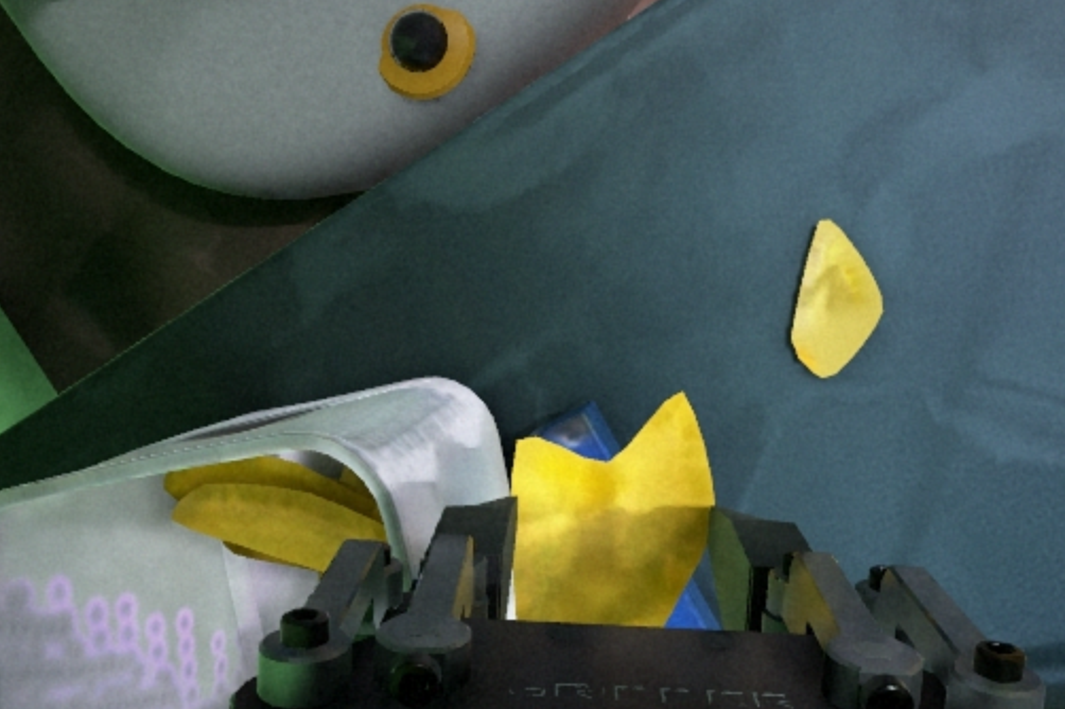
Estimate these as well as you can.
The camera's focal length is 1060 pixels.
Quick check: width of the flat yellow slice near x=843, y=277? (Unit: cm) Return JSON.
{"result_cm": 2.8}
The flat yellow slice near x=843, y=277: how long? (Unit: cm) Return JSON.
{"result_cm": 4.6}
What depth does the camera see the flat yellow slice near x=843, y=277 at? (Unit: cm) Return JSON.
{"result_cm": 36.0}
